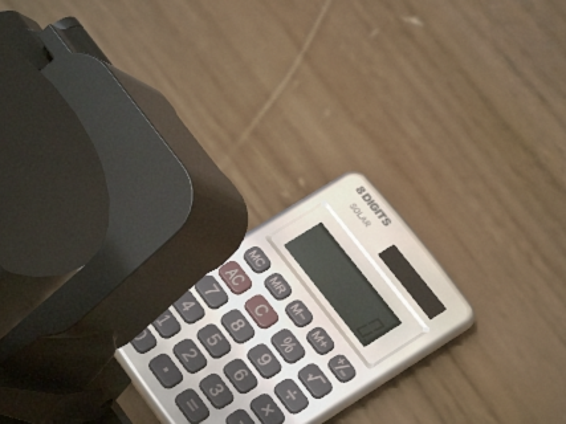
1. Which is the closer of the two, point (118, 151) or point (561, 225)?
It looks like point (118, 151) is nearer.
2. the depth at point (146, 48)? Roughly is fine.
The depth is 68 cm.
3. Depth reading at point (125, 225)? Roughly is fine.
I'd estimate 48 cm.
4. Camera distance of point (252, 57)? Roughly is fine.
Estimated at 68 cm.
